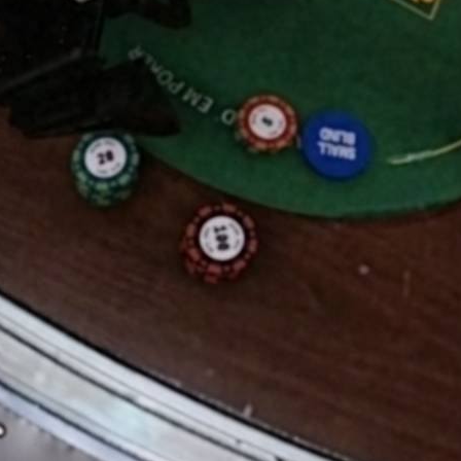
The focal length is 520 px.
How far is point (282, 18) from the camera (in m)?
0.369
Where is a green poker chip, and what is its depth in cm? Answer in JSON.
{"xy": [119, 157], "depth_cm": 29.0}
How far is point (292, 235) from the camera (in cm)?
34.0
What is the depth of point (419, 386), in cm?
34.0
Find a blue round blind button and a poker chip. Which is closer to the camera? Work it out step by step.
Blue round blind button: pixel (330, 131), depth: about 35.2 cm
Poker chip: pixel (223, 226), depth: about 29.0 cm
Comparison: 29.0 < 35.2
Closer to the camera: poker chip
